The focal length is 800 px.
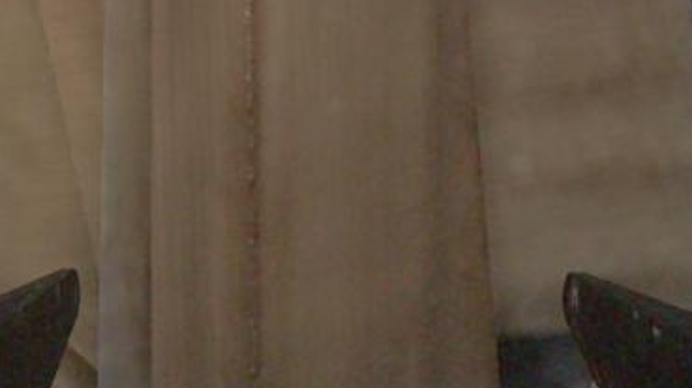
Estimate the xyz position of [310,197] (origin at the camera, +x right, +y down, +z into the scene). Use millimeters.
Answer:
(-8, 1, 178)

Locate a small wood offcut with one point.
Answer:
[327, 2]

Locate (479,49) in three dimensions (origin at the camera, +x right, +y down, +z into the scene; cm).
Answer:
(2.9, -3.2, 18.8)

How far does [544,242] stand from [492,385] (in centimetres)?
3.4

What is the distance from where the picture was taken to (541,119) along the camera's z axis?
18.9cm

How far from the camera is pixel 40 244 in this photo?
0.178 meters

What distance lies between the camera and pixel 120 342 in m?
0.174

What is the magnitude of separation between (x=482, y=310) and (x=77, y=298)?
3.69 inches

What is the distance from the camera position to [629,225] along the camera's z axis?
189 millimetres

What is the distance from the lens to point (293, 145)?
0.585 ft

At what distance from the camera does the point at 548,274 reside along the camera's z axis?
187 mm

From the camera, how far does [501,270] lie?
0.186m

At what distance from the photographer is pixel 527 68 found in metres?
0.189
